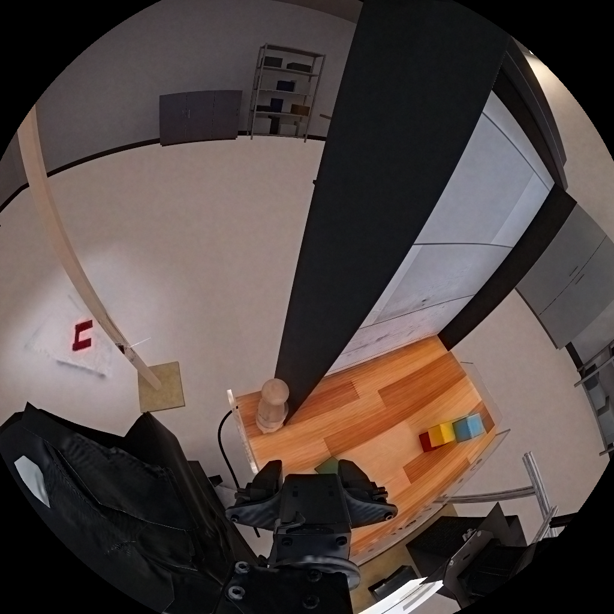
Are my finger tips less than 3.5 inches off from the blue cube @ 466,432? nope
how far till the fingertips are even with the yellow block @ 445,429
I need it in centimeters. 8.0
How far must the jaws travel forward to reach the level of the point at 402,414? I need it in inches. 5.8
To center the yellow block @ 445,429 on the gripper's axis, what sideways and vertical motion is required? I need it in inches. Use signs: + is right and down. 6.9, 0.5
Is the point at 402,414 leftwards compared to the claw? nope
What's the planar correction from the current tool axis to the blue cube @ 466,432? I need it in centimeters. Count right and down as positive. 19.3, 1.3
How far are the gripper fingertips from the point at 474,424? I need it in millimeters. 214
